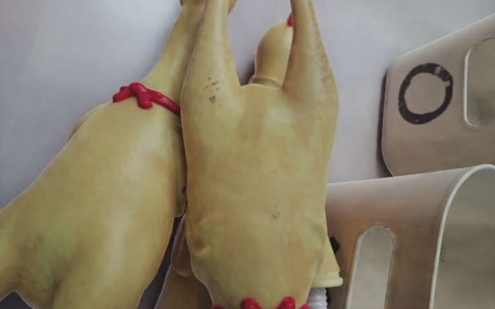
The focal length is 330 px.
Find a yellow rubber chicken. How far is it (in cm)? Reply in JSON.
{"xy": [247, 132], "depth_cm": 16.1}
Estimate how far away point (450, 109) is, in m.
0.292
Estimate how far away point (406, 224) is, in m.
0.178
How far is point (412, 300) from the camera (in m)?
0.159
